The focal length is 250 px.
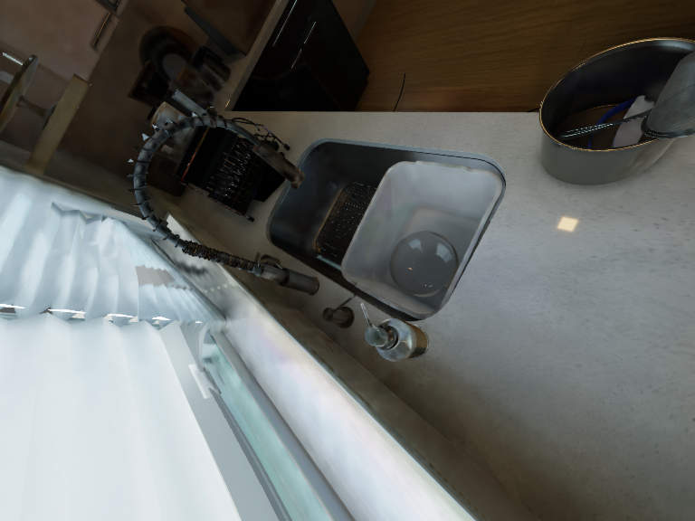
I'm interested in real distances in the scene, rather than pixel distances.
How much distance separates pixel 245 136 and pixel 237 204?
0.593 metres

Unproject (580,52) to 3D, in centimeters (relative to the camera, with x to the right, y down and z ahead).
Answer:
(125.5, -112.3, 133.5)

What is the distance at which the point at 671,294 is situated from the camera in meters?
0.330

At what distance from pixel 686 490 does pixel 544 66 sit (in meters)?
1.931

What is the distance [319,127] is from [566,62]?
151.3 centimetres

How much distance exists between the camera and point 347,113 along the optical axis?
0.820 meters

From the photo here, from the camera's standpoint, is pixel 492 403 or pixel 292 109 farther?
pixel 292 109

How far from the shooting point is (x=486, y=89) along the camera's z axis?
1.579 metres

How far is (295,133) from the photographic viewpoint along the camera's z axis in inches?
37.84

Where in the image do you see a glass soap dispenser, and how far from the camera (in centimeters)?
(395, 347), 37.8 centimeters

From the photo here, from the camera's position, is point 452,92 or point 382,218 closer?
point 382,218

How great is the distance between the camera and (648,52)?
1.124 ft

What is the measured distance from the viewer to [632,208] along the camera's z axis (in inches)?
14.76

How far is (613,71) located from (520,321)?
0.409 metres

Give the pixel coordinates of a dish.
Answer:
(413, 256)

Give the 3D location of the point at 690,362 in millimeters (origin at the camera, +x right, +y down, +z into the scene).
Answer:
(424, 126, 306)

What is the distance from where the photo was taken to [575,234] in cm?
40.3

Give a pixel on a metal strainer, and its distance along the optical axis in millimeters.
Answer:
(672, 125), 283 millimeters

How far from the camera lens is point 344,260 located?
69.5 cm

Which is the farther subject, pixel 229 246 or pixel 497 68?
pixel 497 68
